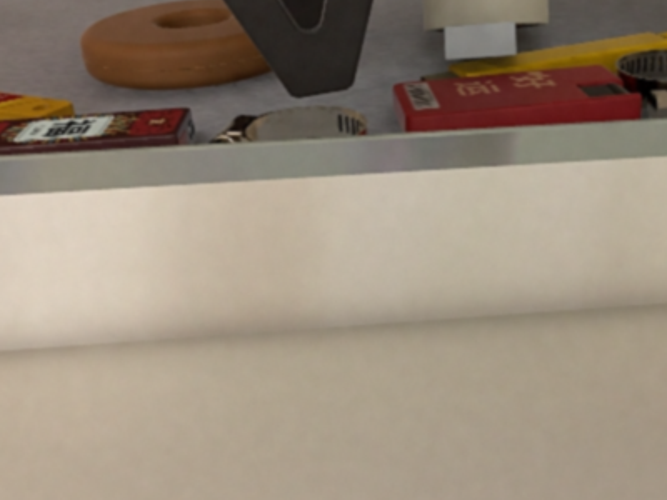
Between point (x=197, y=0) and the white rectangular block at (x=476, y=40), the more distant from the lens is point (x=197, y=0).
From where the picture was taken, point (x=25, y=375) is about 152 millimeters away.
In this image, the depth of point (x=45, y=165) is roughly 142 millimeters.
